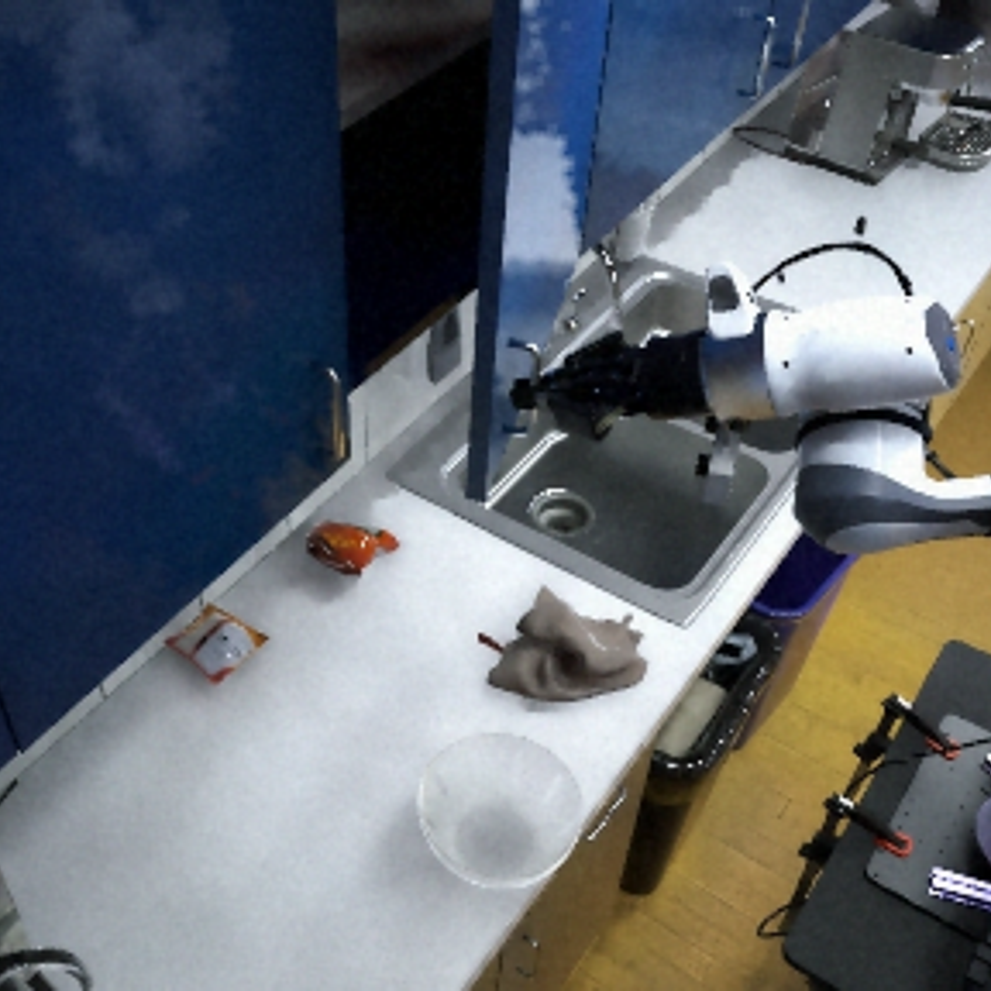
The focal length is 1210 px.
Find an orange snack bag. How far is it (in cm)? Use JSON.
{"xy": [335, 552], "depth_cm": 182.2}
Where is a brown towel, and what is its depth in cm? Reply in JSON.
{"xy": [548, 645], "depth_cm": 170.8}
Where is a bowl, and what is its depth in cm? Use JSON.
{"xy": [517, 810], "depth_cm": 155.1}
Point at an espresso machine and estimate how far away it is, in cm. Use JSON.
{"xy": [865, 146], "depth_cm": 256.6}
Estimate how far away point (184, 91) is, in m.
0.802
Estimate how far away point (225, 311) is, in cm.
93.8
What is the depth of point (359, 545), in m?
1.834
